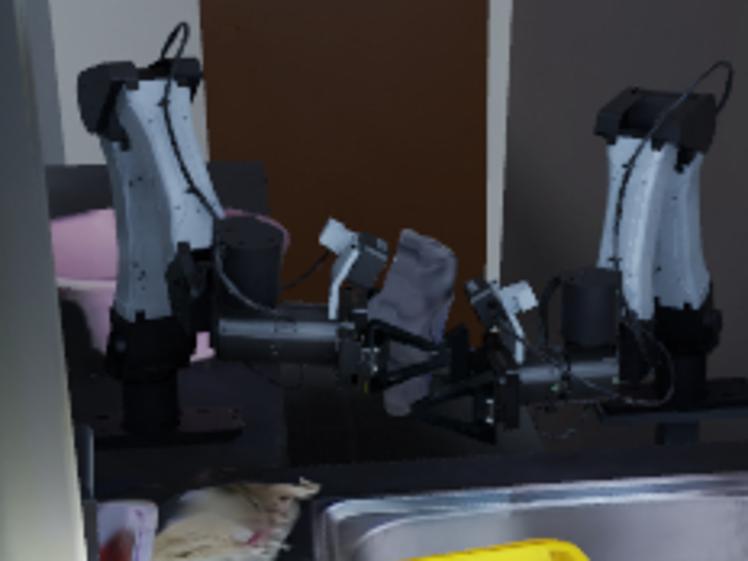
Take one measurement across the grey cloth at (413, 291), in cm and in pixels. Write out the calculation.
Physical size ≈ 8.7 cm
Edges: (402, 328), (431, 238)
Size in pixels = √((431 − 402)² + (328 − 238)²) = 95 px
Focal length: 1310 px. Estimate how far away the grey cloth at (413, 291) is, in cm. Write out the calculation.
Depth = focal length × physical size ÷ size in pixels = 1310 × 8.7 ÷ 95 = 120.0 cm
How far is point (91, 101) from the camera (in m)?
1.291
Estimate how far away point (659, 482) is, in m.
1.401
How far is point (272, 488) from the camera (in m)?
1.353
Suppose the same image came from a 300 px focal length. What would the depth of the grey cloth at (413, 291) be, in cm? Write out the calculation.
Depth = focal length × physical size ÷ size in pixels = 300 × 8.7 ÷ 95 = 27.5 cm
